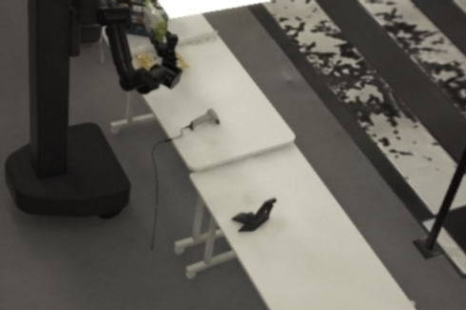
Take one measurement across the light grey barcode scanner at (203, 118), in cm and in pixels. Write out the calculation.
Actual span ~ 14.0 cm
Endpoints: (190, 122), (217, 115)
Apparent span = sqrt((217 - 190)**2 + (122 - 115)**2) = 28 px
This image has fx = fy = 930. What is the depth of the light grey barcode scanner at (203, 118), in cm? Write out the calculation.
Distance from the camera = focal length * actual span / apparent span = 930 * 14.0 / 28 = 465.0 cm
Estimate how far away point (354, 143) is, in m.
5.776
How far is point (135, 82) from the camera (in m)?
4.042
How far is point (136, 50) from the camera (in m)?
4.909
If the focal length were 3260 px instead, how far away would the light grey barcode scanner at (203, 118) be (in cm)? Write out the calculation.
Distance from the camera = focal length * actual span / apparent span = 3260 * 14.0 / 28 = 1630.0 cm
